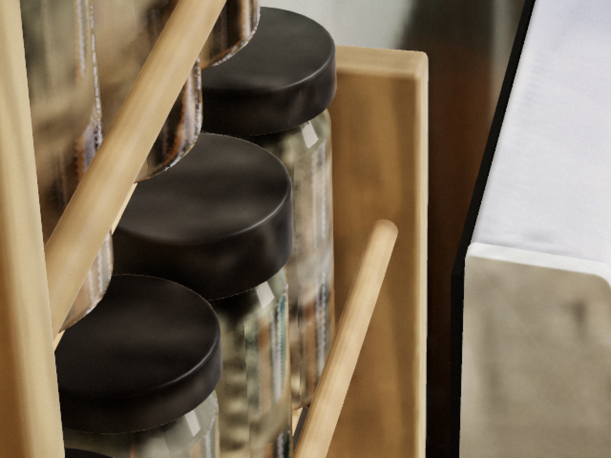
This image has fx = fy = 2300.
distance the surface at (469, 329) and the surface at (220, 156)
34.7cm
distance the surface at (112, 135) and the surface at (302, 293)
24.7cm
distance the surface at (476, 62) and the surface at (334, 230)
95.3cm
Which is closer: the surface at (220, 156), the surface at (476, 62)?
The surface at (220, 156)
